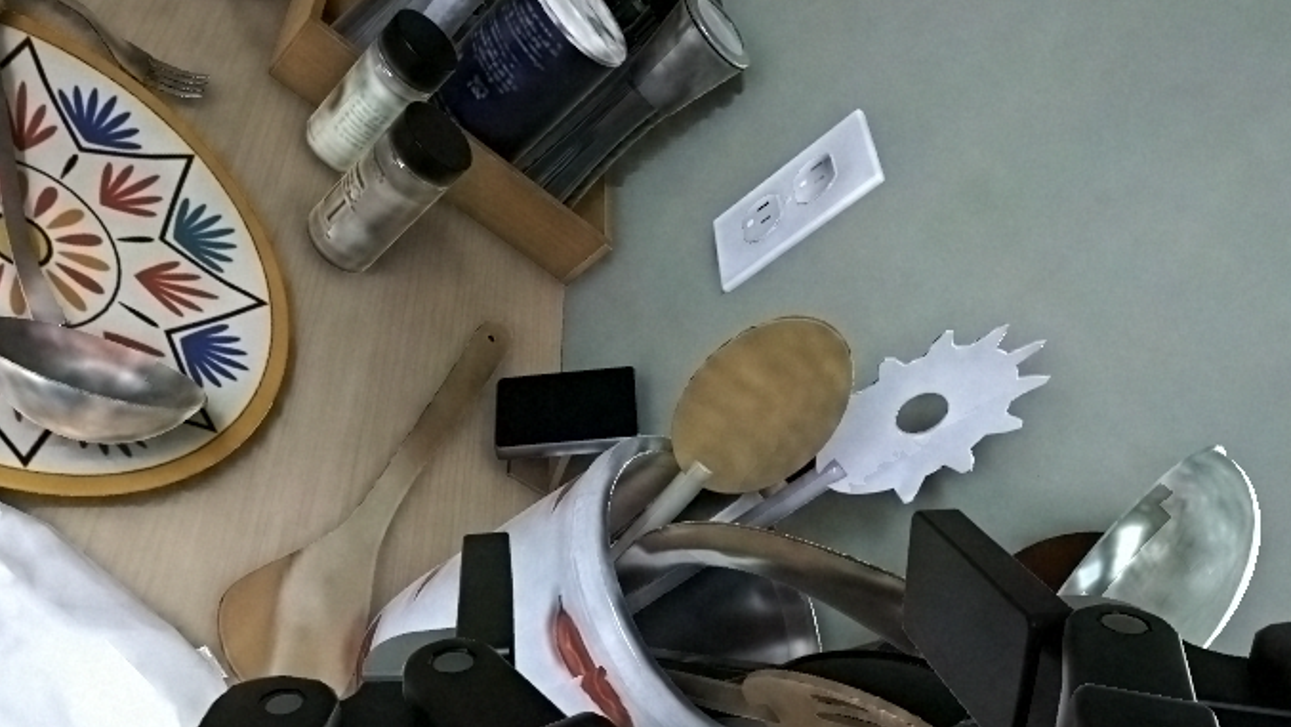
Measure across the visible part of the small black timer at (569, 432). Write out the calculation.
Physical size ≈ 9.0 cm
Endpoints: (494, 440), (640, 426)
Size in the image = √((640 − 494)² + (440 − 426)²) = 147 px
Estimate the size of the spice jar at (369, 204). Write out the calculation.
Physical size ≈ 11.2 cm
Endpoints: (319, 255), (453, 121)
Size in the image = √((453 − 319)² + (255 − 121)²) = 190 px
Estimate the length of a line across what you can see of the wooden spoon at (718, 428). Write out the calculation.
Physical size ≈ 5.3 cm
Endpoints: (692, 375), (750, 492)
Size in the image = √((750 − 692)² + (492 − 375)²) = 131 px
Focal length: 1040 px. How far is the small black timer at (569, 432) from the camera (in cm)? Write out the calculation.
Distance = focal length × physical size / size in the image = 1040 × 9.0 / 147 = 63.7 cm
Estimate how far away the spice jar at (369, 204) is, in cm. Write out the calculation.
Distance = focal length × physical size / size in the image = 1040 × 11.2 / 190 = 61.3 cm
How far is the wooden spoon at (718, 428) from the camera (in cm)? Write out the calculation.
Distance = focal length × physical size / size in the image = 1040 × 5.3 / 131 = 42.1 cm
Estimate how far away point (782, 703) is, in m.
0.348
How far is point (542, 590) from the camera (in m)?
0.409
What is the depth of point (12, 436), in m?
0.431
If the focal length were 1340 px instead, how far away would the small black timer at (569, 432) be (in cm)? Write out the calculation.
Distance = focal length × physical size / size in the image = 1340 × 9.0 / 147 = 82.0 cm
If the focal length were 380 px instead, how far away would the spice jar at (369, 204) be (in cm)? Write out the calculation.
Distance = focal length × physical size / size in the image = 380 × 11.2 / 190 = 22.4 cm
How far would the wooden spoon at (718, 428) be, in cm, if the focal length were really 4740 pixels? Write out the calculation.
Distance = focal length × physical size / size in the image = 4740 × 5.3 / 131 = 191.8 cm
